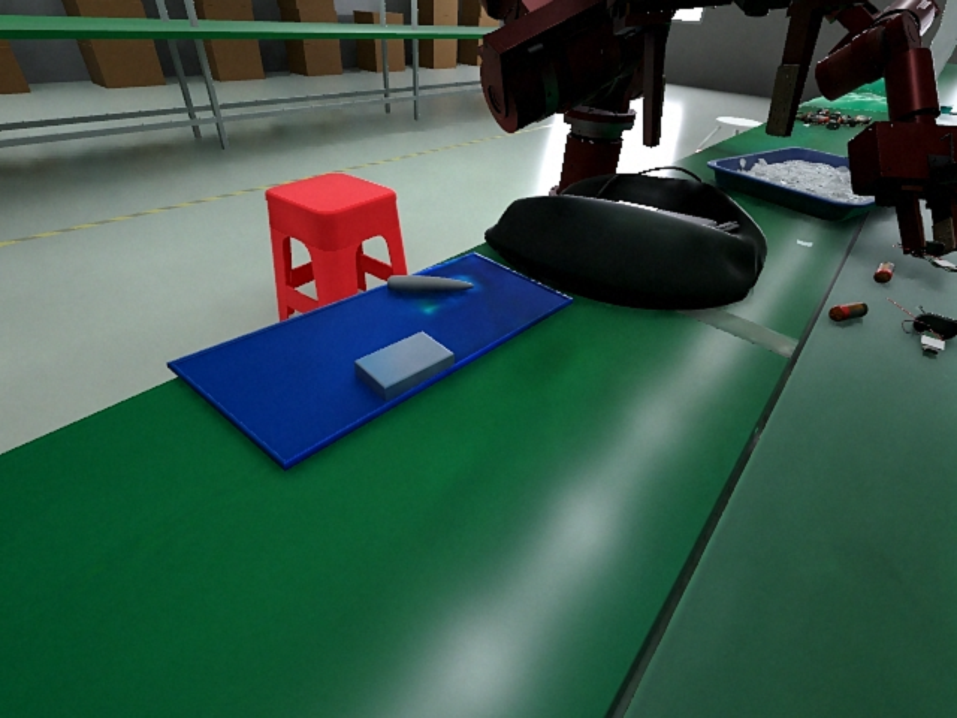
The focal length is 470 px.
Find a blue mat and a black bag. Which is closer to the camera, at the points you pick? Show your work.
Blue mat: pixel (292, 394), depth ≈ 33.3 cm
Black bag: pixel (640, 262), depth ≈ 45.2 cm
Comparison: 33.3 < 45.2
Closer to the camera: blue mat
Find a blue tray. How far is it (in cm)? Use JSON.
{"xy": [778, 192], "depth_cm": 73.8}
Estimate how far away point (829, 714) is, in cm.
19.9
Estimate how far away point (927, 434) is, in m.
0.342
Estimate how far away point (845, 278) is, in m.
0.554
